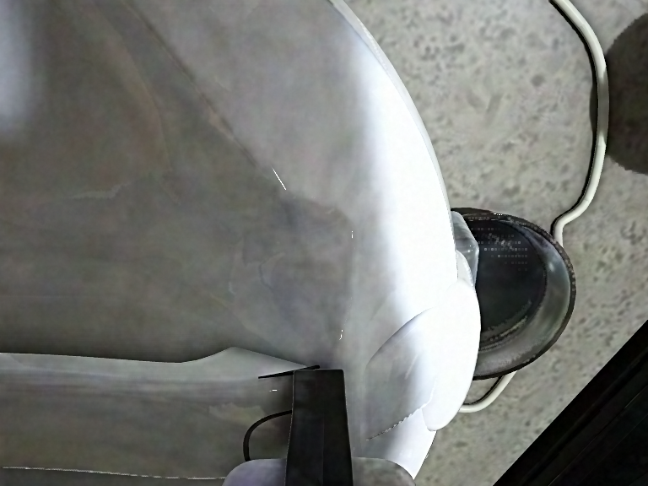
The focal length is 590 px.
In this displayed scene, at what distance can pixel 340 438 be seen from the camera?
0.116 m

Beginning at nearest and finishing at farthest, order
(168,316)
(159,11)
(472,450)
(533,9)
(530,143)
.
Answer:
1. (159,11)
2. (168,316)
3. (533,9)
4. (530,143)
5. (472,450)

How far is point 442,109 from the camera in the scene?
1.259 ft

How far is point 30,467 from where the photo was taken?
0.481ft

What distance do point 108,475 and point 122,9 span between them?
0.131 meters

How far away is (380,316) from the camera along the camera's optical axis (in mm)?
149

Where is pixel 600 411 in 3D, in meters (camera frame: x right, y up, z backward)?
(0.216, -0.132, -0.463)

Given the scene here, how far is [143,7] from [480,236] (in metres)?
0.332

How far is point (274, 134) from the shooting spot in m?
0.133

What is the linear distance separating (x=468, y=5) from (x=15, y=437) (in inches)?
13.01

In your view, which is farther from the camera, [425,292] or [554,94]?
[554,94]

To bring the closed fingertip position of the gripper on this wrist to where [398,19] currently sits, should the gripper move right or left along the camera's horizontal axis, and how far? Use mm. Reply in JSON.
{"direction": "right", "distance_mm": 46}

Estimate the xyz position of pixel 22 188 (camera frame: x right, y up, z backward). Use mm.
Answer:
(-72, 13, -142)

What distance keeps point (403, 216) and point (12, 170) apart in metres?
0.095

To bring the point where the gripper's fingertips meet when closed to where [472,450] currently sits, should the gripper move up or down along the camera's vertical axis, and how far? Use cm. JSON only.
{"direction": "down", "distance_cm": 13.8}

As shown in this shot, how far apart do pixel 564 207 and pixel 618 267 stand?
0.067 m

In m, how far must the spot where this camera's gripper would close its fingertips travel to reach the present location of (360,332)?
0.019

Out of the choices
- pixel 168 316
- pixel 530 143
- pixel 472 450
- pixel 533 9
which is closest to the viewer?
pixel 168 316

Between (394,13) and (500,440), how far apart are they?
0.350 meters

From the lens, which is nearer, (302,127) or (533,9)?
(302,127)

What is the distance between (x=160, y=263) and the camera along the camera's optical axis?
5.78 inches

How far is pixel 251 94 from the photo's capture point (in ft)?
0.429

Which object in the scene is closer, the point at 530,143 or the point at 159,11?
the point at 159,11

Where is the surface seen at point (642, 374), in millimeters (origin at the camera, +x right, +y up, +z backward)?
(239, -98, -444)

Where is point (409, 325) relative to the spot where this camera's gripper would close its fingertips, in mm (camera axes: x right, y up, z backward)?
(24, 16, -15)

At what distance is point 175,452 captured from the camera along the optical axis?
14.0 centimetres

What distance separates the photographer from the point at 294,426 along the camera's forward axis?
11.9 cm
